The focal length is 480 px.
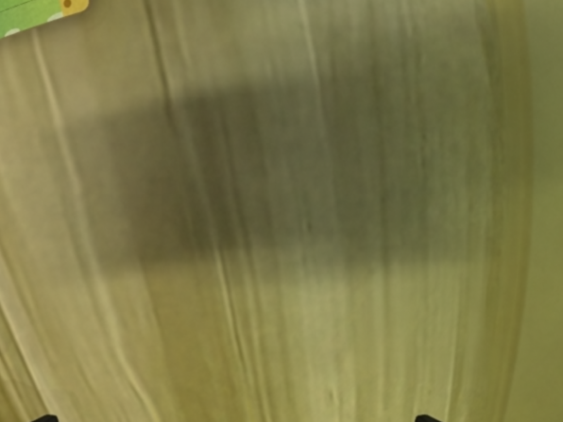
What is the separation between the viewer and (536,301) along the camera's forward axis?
229 mm

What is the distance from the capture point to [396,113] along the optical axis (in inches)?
7.72

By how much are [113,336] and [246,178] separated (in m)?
0.10

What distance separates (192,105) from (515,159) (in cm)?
14.6

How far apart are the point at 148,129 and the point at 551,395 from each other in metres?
0.27

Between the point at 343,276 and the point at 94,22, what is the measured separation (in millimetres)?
155

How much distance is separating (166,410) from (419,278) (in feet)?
0.49

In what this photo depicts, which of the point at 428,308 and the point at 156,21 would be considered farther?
the point at 428,308

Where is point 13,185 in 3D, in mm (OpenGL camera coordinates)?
(-121, 14, -194)

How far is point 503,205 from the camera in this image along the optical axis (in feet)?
0.69

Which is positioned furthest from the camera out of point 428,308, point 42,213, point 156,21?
point 428,308

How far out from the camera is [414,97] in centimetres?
19.4

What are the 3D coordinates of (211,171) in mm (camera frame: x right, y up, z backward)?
(-29, 17, -199)

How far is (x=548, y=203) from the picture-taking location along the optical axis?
212 mm

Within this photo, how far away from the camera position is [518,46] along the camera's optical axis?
189 millimetres

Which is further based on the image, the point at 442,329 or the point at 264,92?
the point at 442,329

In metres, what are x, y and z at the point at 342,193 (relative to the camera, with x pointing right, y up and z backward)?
(0.026, 0.008, -0.205)

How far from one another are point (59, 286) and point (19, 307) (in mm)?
29

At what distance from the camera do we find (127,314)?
0.22m

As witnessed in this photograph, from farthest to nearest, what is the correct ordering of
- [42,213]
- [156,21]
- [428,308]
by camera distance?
[428,308] → [42,213] → [156,21]

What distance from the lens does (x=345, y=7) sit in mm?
181

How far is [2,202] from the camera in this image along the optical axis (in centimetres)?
19.6

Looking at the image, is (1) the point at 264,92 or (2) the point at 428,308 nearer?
(1) the point at 264,92
